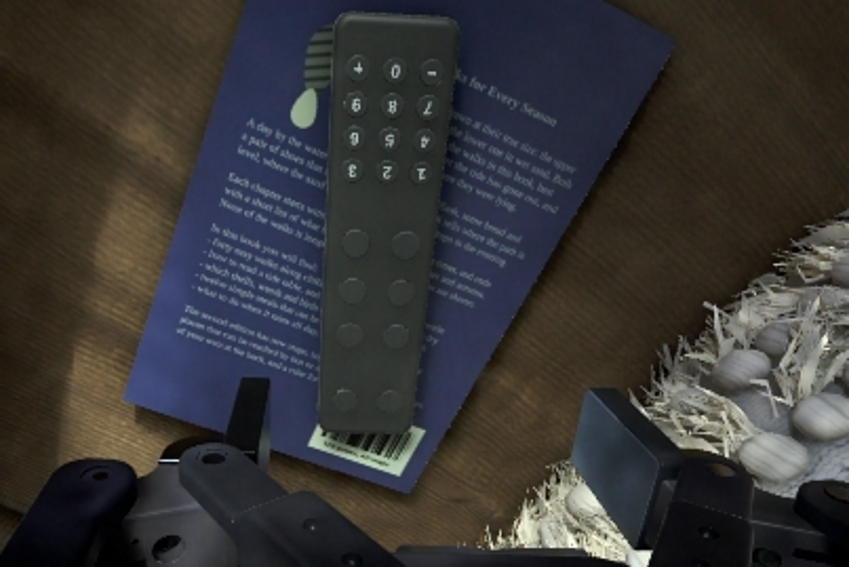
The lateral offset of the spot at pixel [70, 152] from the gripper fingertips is 5.0 inches to the left.
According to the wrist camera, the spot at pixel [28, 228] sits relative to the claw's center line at 0.8 inches up.
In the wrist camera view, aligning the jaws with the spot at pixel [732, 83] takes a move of 5.4 inches to the right and 3.1 inches up.
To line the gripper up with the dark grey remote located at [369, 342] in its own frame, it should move 0.2 inches to the left and 0.9 inches down.
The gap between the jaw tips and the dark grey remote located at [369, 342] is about 4.4 inches.
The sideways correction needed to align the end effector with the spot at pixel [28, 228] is 5.9 inches to the left.
